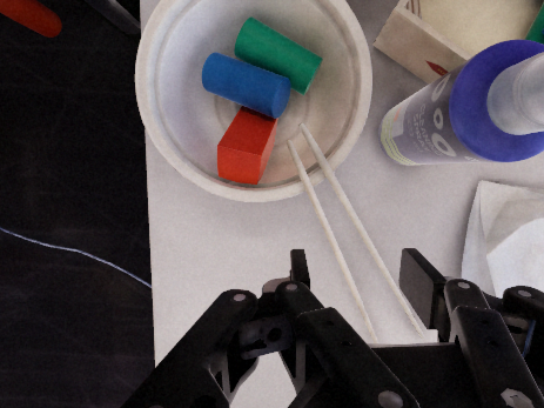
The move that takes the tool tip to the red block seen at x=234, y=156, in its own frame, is 0.067 metres left, 0.046 metres up and 0.062 metres forward.
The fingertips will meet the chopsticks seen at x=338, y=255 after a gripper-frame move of 0.005 metres right, 0.027 metres down and 0.069 metres forward.
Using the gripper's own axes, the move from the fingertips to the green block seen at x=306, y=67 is 0.019 metres left, 0.104 metres up and 0.097 metres forward.
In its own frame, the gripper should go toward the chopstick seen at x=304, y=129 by 0.022 metres left and 0.063 metres up.
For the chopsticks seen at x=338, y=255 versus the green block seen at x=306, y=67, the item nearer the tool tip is the chopsticks.
